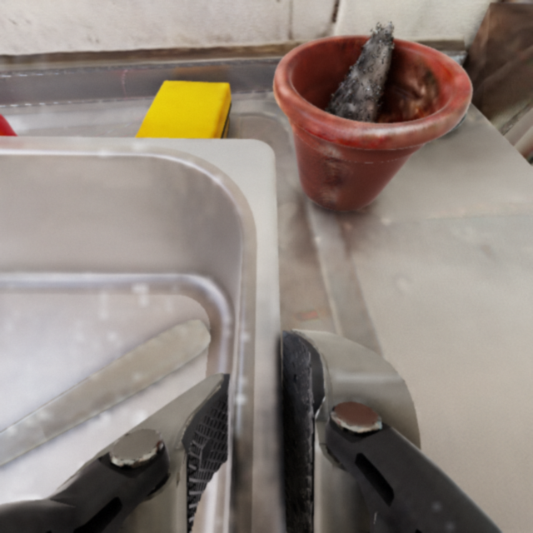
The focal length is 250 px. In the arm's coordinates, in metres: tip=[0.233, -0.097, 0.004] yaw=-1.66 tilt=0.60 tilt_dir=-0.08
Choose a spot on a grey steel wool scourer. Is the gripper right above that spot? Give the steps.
Grey steel wool scourer: at (361, 82)
Going straight down, the gripper lands at: (261, 399)
Offset right in the picture: about 0.073 m
Offset up in the picture: about 0.203 m
Picture right, in the arm's axes = (cos(yaw), sin(yaw)) = (cos(-1.66), sin(-1.66)) = (-0.089, -0.996)
Picture up, in the arm's axes = (-sin(yaw), cos(yaw)) = (0.996, -0.089)
Move = offset right * picture right + offset up * picture up = 0.073 * (-0.089, -0.996) + 0.203 * (0.996, -0.089) = (0.196, -0.091) m
Goal = tip + move = (0.233, -0.097) + (0.196, -0.091) = (0.429, -0.188) m
Length of the move = sqrt(0.196^2 + (-0.091)^2) = 0.216 m
Lined up (within 0.02 m)? 0.216 >= 0.02, so no
